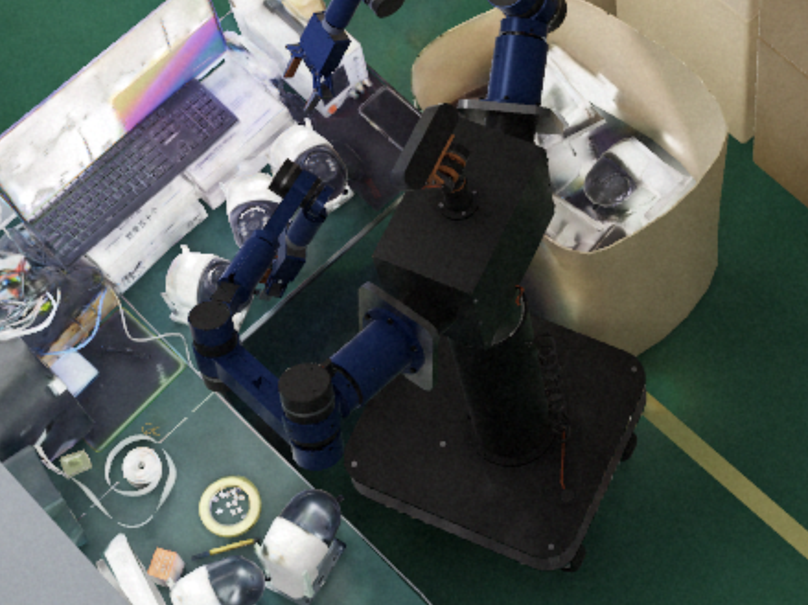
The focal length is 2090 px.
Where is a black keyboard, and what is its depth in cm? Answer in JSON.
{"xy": [138, 153], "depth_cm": 415.6}
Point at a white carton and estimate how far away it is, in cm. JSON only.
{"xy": [271, 116], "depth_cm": 419.1}
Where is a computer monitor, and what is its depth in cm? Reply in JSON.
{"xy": [63, 153], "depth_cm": 405.3}
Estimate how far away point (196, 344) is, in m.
3.52
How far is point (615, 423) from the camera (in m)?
4.35
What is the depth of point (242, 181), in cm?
404.0
